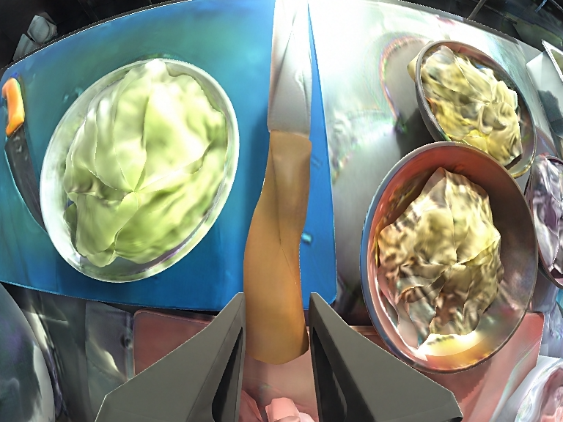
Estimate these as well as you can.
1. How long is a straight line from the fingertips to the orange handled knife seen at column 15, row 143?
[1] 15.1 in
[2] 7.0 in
1
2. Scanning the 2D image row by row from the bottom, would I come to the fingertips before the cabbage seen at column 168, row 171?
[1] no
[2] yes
2
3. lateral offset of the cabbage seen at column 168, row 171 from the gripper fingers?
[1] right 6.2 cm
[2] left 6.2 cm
2
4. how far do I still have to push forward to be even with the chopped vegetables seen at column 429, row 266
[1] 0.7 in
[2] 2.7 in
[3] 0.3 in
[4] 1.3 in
2
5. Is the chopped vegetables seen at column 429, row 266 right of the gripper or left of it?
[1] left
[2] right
2
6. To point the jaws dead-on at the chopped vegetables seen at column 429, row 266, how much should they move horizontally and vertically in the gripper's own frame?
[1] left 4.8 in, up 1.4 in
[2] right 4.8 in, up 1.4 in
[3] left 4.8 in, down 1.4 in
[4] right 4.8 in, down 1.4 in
4
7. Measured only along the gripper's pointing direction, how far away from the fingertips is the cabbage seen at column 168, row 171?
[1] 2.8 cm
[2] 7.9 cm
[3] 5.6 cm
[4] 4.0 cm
3
